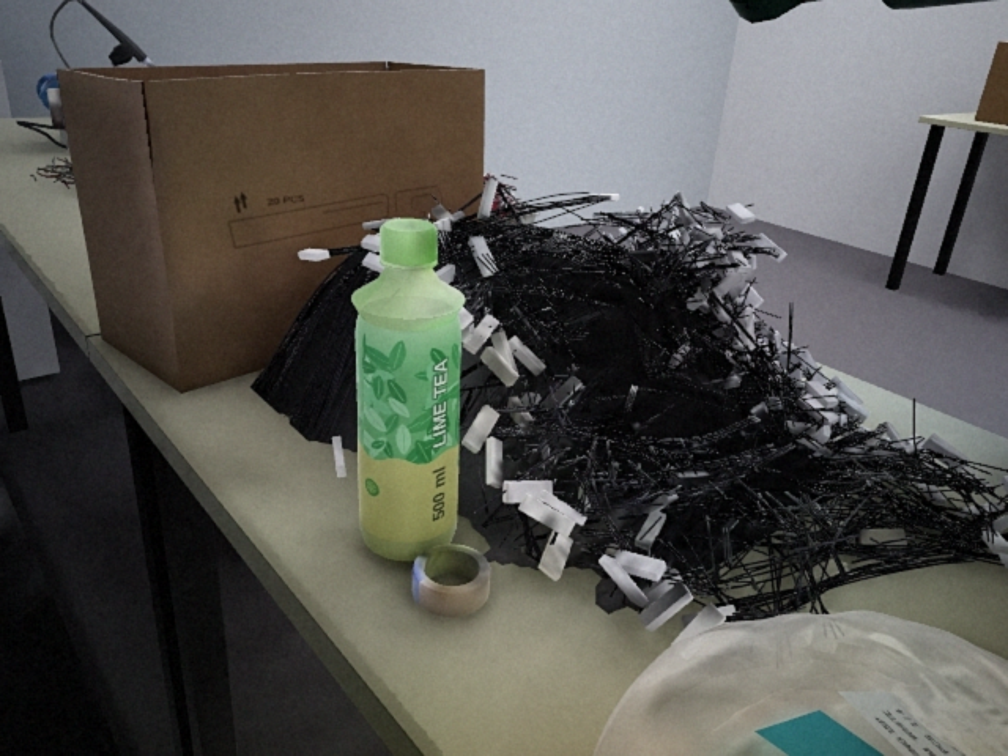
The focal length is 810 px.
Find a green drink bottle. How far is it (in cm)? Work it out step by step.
Position in the image: (403, 493)
Opposite edges: (357, 408), (459, 411)
Size in the image = √((459 − 357)² + (411 − 408)²) = 102 px
True size ≈ 6.1 cm
Distance from the camera = focal length × true size / size in the image = 810 × 6.1 / 102 = 48.4 cm
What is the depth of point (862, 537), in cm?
56.0
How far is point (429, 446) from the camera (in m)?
0.475
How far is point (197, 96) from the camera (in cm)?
62.7
